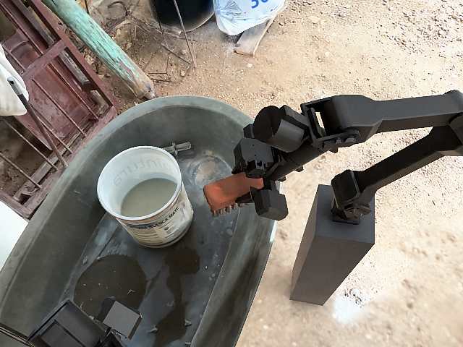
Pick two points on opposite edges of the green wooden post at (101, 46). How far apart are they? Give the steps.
True span: about 12.4 cm
Opposite edges: (94, 54), (110, 38)
Span in pixels = sqrt((110 - 94)^2 + (54 - 38)^2) = 23 px
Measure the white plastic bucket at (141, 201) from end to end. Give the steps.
True span: about 24.3 cm
Opposite edges: (112, 157), (187, 230)
Span in pixels = sqrt((187 - 112)^2 + (230 - 157)^2) = 105 px
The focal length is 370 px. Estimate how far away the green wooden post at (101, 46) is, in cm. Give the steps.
Distance from the camera = focal length * true span / span in pixels = 370 * 12.4 / 23 = 199.5 cm
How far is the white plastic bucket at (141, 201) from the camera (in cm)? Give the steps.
Distance from the camera = focal length * true span / span in pixels = 370 * 24.3 / 105 = 85.6 cm
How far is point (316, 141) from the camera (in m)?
0.552
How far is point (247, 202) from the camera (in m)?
0.704
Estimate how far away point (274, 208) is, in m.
0.622
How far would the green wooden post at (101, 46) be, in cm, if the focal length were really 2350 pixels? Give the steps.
Distance from the camera = focal length * true span / span in pixels = 2350 * 12.4 / 23 = 1267.0 cm
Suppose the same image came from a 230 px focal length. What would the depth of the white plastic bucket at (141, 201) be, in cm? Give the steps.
Distance from the camera = focal length * true span / span in pixels = 230 * 24.3 / 105 = 53.2 cm
